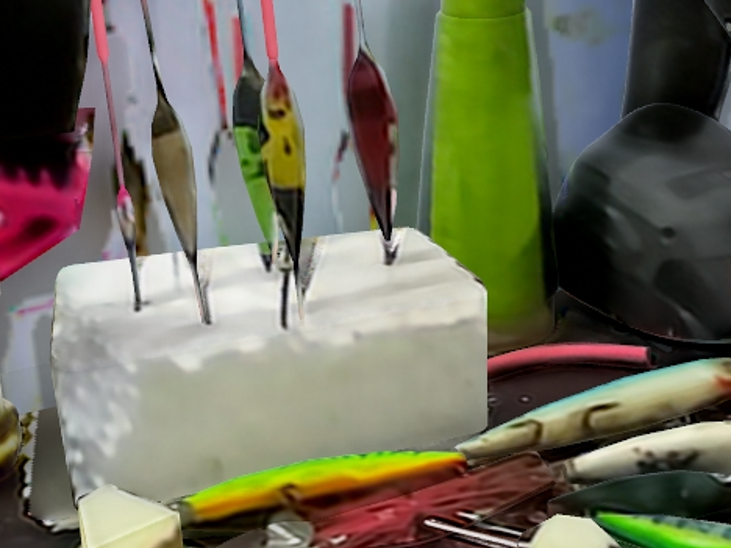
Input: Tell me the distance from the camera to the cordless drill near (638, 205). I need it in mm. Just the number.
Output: 743
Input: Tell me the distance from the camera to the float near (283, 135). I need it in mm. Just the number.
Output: 646
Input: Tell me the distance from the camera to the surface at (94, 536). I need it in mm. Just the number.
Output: 597
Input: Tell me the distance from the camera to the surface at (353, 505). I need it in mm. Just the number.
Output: 650
